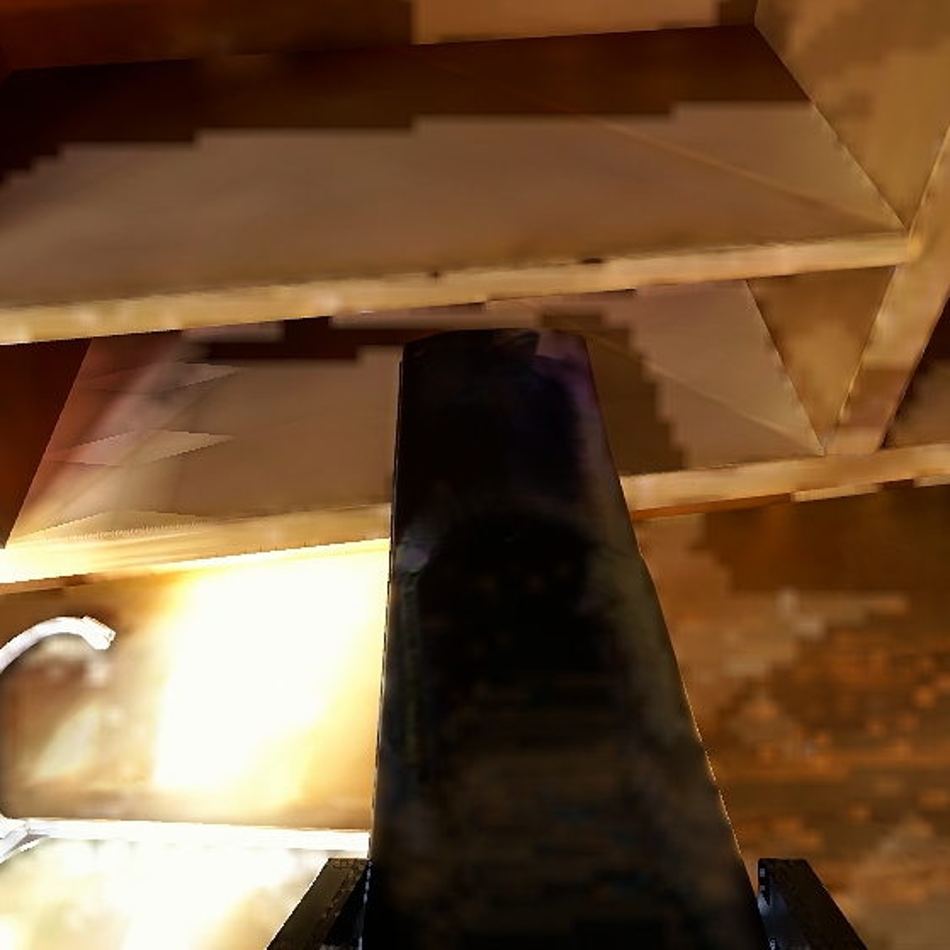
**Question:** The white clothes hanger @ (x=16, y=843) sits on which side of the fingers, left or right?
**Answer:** left

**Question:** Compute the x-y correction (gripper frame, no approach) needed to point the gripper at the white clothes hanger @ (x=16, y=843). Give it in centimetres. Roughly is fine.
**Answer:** left 23 centimetres; down 7 centimetres

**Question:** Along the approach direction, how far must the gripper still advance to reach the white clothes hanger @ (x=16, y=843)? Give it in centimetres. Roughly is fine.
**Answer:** 20 centimetres

